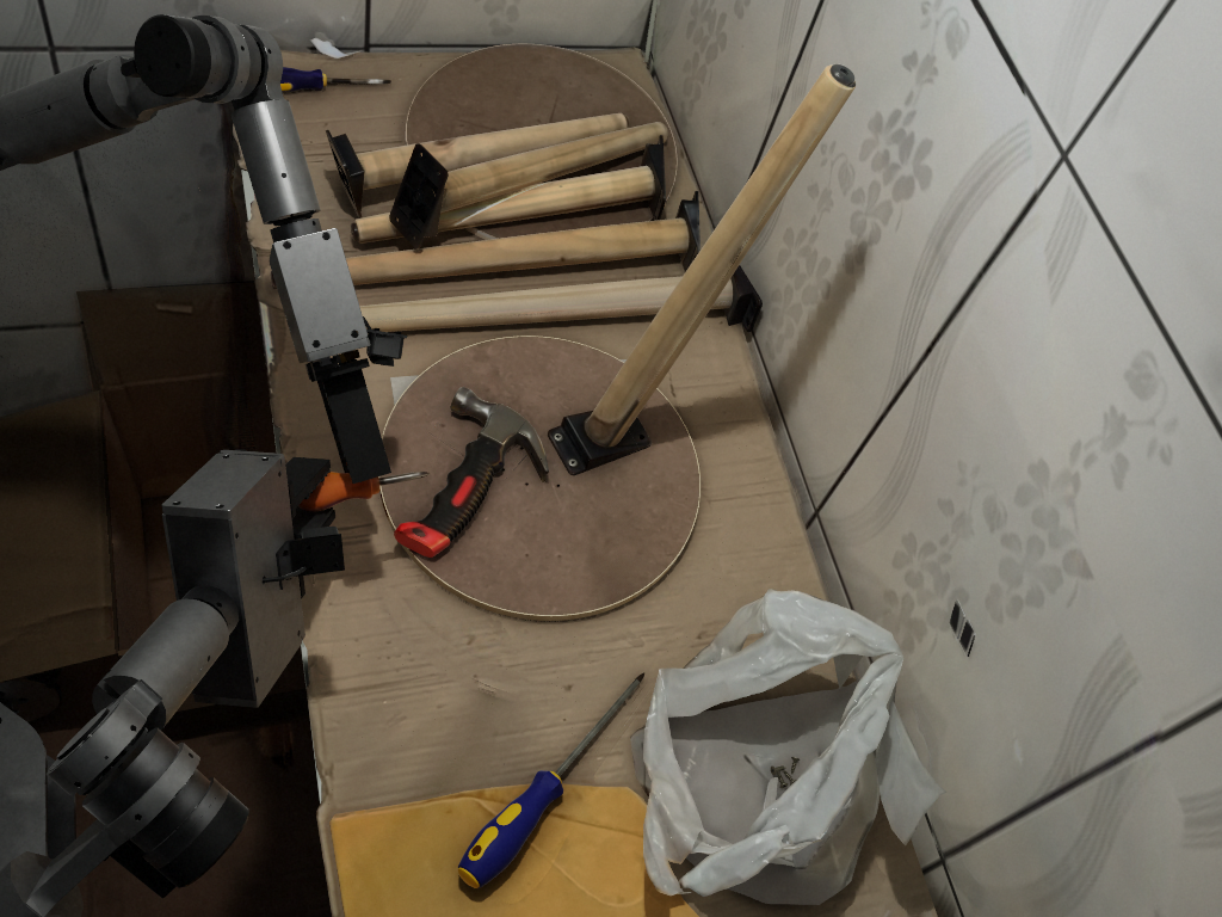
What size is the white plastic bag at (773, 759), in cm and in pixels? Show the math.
True size ≈ 21.9 cm
Edge pixels: (729, 621), (819, 904)
Size in the image = √((819 - 729)² + (904 - 621)²) = 297 px
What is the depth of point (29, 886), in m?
0.611
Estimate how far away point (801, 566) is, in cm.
106.1
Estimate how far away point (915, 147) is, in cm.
87.9
